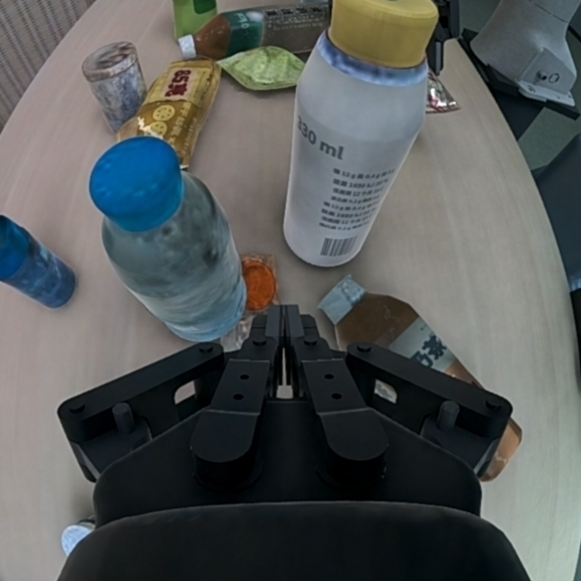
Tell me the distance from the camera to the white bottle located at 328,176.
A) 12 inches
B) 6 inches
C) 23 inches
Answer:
B
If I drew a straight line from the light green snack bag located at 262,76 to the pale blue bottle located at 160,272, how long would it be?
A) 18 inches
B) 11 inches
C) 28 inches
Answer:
B
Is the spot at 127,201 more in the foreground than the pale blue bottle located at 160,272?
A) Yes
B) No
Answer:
A
